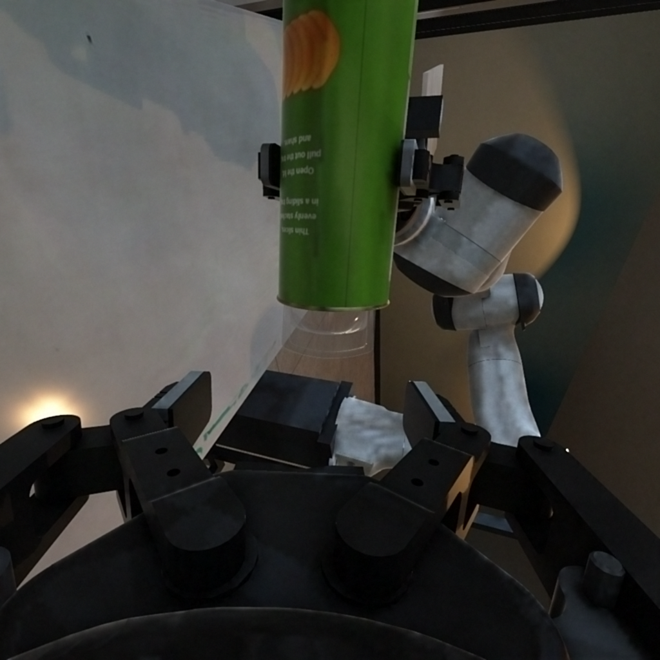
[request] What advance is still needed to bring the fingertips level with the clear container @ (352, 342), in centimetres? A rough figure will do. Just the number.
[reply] 8
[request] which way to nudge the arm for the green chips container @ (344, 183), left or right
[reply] right
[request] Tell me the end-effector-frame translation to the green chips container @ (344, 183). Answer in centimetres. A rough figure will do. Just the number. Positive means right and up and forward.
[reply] 2, 9, 4
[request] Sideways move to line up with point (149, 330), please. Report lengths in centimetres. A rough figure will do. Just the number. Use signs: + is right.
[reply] -14
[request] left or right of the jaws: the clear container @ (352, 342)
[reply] right
